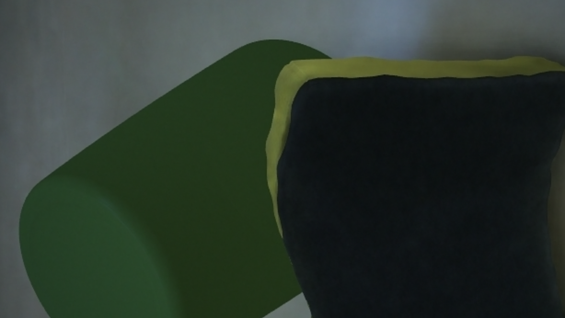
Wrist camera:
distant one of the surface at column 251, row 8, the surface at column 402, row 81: The surface at column 251, row 8
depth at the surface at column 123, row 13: 0.299 m
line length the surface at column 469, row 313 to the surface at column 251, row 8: 0.116 m
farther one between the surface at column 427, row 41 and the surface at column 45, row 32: The surface at column 45, row 32
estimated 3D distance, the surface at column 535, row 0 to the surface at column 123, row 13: 0.149 m
